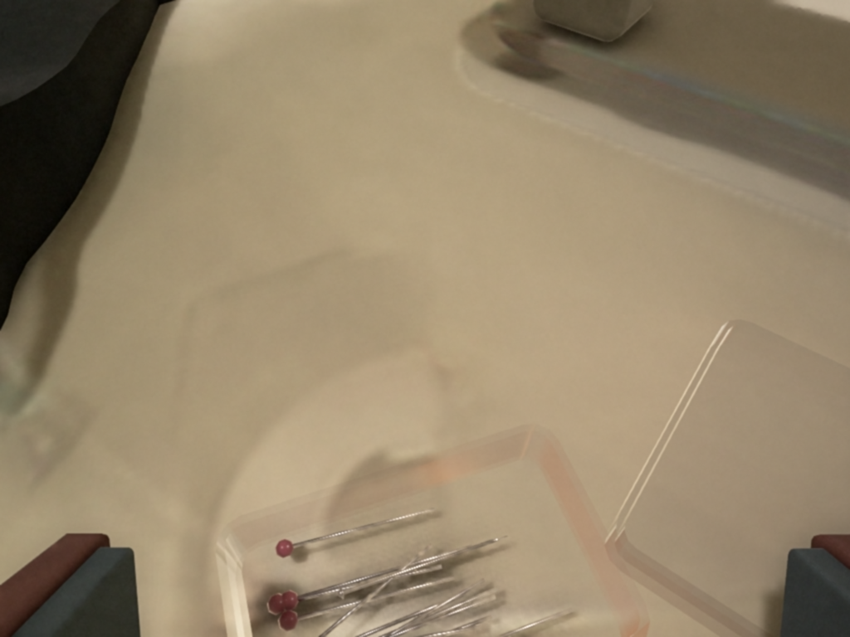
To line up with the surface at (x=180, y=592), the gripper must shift left.
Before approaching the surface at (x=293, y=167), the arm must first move 35 millimeters left and 54 millimeters up.
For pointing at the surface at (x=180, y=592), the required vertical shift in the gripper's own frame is down.
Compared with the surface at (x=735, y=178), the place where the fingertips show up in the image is lower.
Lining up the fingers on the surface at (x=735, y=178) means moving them 69 millimeters right and 51 millimeters up.
